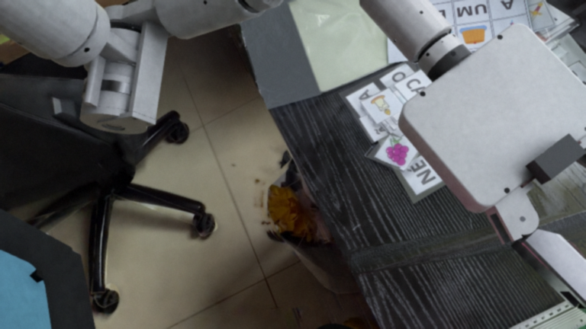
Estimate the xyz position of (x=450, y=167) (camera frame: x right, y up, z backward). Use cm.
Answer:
(14.6, -0.2, -49.1)

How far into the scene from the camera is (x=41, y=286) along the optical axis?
0.309m

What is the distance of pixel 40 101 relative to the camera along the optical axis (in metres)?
1.349

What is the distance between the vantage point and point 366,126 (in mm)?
782

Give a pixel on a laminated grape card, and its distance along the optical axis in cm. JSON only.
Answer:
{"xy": [399, 152], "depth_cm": 74.6}

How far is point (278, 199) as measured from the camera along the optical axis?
3.670 feet

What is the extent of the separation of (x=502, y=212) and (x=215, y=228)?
1.224m

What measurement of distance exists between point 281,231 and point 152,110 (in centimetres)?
53.8

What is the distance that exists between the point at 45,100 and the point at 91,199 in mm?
305

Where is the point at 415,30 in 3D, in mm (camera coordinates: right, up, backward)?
(121, 132, -522)

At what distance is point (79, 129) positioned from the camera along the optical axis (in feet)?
4.146

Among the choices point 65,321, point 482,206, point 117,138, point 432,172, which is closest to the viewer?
point 65,321

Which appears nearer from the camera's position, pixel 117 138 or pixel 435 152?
pixel 435 152

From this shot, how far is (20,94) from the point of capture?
1.384 meters

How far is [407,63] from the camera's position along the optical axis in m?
0.820

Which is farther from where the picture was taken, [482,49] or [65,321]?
[482,49]

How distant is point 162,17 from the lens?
0.631m

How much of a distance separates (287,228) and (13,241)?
835 mm
